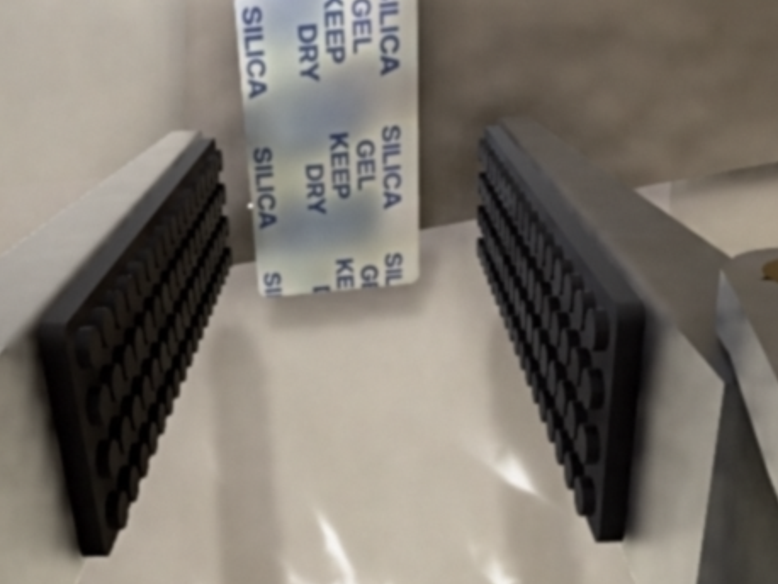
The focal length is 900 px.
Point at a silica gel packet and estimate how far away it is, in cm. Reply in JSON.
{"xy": [321, 177], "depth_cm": 13.4}
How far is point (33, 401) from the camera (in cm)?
6.2
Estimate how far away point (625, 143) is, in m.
0.138
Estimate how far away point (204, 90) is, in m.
0.144
